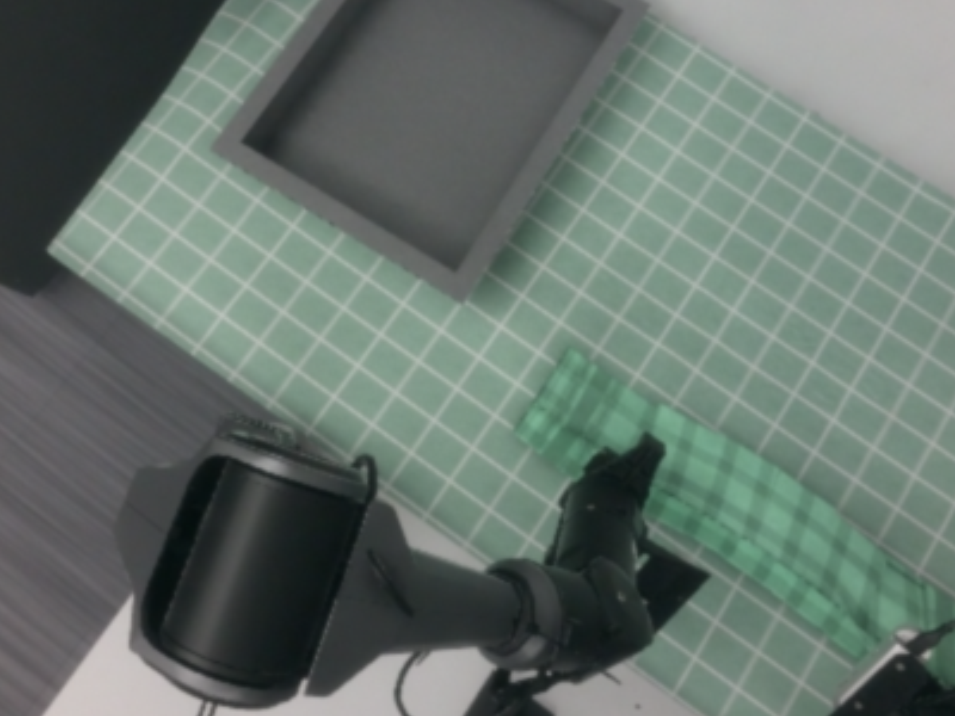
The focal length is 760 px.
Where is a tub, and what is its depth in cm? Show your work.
Position in the image: (447, 5)
Edges: (315, 5), (556, 156)
Span in the image = √((556 - 315)² + (156 - 5)²) = 284 px
Actual span ≈ 29.5 cm
Depth = focal length · actual span / span in the image = 760 · 29.5 / 284 = 78.9 cm
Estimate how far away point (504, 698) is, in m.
0.418
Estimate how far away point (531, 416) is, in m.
0.754
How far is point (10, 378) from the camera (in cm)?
148.7
